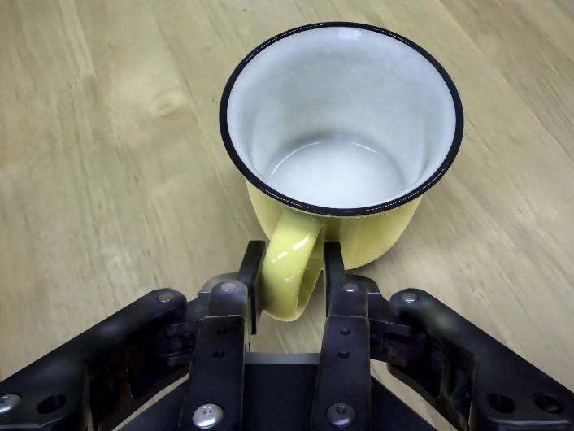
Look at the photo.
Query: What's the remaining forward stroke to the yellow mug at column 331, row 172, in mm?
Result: 68 mm
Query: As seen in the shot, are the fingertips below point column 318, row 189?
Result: yes
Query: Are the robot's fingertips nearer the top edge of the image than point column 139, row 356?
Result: yes
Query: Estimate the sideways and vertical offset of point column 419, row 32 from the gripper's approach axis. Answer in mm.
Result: right by 85 mm; up by 101 mm
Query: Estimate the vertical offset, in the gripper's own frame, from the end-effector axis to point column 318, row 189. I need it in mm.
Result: up by 15 mm
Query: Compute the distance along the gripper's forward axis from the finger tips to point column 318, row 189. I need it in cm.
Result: 5.9 cm
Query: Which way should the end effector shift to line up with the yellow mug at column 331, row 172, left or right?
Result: right
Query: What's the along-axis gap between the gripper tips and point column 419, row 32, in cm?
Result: 16.4 cm
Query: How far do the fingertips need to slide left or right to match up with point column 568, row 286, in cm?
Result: right by 14.2 cm
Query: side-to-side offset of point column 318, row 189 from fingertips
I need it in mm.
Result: right by 11 mm
